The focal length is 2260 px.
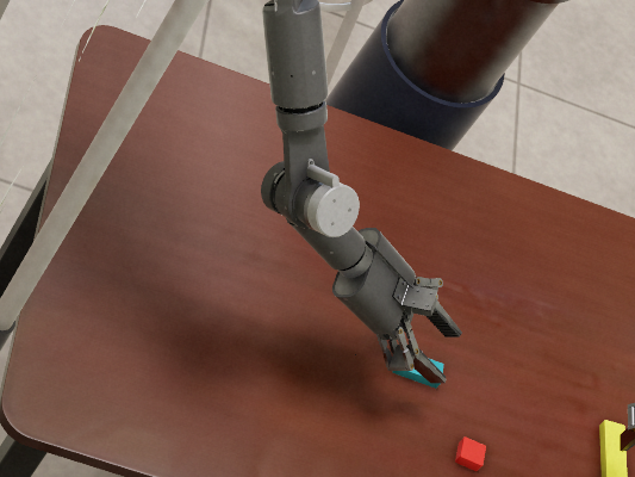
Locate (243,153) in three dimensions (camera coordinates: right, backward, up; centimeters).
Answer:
(-9.0, -274.7, 10.4)

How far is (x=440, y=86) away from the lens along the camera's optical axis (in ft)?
9.386

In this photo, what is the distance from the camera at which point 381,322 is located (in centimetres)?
249.6

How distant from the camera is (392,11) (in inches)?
115.20

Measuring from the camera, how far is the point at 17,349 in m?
2.459

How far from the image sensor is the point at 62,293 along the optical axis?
2.524 m

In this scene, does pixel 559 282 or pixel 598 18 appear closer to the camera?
pixel 559 282

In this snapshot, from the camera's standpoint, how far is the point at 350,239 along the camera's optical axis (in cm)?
244.0

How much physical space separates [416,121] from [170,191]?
393 millimetres

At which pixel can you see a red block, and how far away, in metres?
(475,453), 2.623 metres

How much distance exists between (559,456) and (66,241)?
0.642 meters

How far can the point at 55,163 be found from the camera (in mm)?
2619

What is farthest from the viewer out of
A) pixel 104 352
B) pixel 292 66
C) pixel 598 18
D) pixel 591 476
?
pixel 598 18

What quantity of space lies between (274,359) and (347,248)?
0.218 metres

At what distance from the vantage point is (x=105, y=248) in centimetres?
258.2

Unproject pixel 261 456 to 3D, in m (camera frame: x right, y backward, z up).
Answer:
(-0.062, -2.516, -0.242)

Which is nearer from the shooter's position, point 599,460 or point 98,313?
point 98,313

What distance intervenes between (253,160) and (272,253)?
0.133 m
